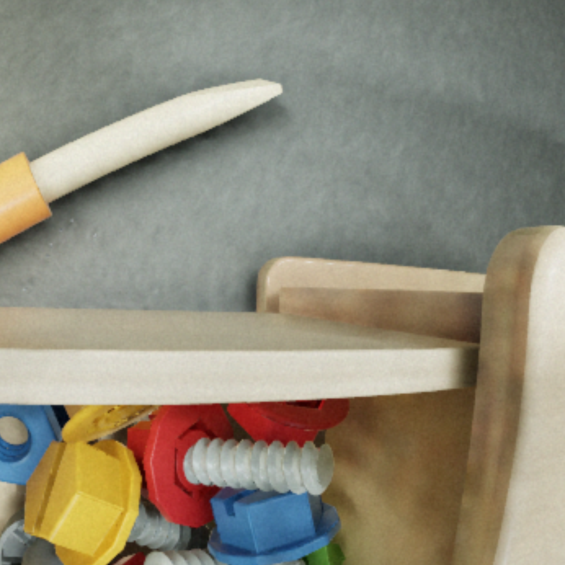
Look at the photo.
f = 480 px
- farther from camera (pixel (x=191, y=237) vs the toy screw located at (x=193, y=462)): Pixel (x=191, y=237).
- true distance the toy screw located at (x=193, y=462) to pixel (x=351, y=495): 4.8 centimetres.
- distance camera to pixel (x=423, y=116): 17.5 centimetres.
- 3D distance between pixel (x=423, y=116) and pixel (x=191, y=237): 10.1 centimetres.
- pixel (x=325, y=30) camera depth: 16.0 centimetres.
